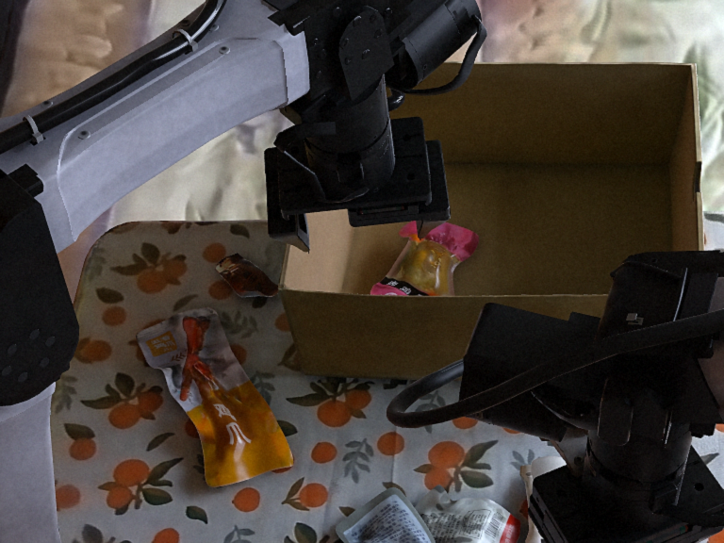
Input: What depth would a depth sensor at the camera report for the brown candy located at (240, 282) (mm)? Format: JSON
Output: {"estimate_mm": 1191}
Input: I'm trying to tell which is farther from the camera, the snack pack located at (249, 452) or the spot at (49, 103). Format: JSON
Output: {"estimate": "snack pack located at (249, 452)"}
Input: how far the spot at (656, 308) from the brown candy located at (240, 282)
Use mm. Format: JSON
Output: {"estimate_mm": 573}
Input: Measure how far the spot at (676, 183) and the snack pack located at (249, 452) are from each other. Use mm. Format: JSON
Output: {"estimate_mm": 425}
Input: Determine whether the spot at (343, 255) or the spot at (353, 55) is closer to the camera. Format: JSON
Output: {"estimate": "spot at (353, 55)"}
